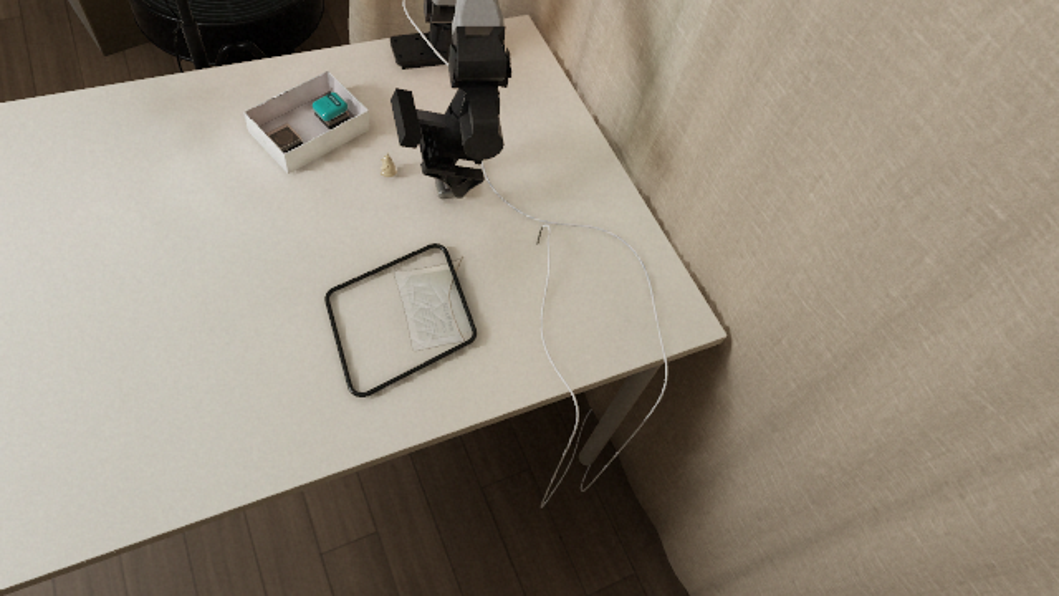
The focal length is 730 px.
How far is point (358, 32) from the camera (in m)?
1.588
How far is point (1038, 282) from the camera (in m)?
0.687
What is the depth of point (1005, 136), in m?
0.673
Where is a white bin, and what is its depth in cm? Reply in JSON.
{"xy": [278, 115], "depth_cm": 125.7}
